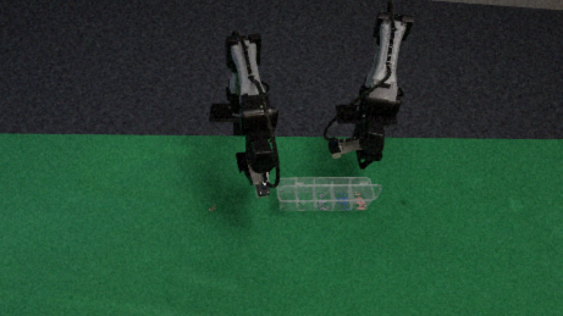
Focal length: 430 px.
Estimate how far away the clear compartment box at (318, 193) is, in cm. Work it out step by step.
Actual span ≈ 28.3 cm
Edge pixels: (277, 193), (379, 193)
Span in the image = 379 - 277 = 102 px
Depth = focal length * actual span / span in the image = 430 * 28.3 / 102 = 119.3 cm
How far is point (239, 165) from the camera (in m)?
1.124
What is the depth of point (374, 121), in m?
1.110
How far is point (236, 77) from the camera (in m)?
1.267
